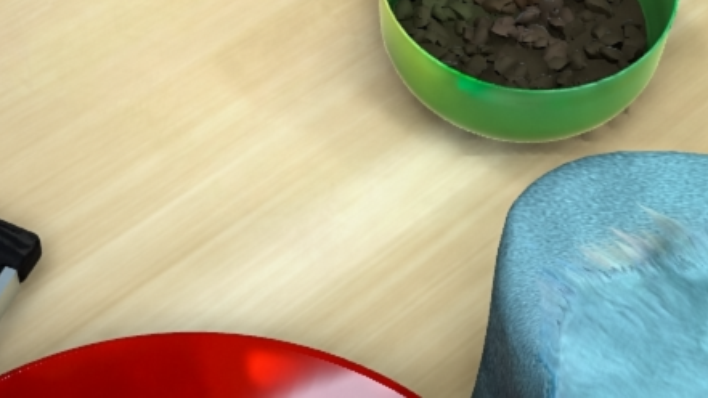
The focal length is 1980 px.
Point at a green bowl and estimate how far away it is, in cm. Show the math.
Position in the image: (471, 109)
Edges: (378, 4), (677, 4)
Size in the image = 677 − 378 = 299 px
Physical size ≈ 12.2 cm
Depth = focal length × physical size / size in the image = 1980 × 12.2 / 299 = 80.8 cm
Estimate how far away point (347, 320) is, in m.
0.73
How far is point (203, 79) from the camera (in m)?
0.79
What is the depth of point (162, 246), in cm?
74.2
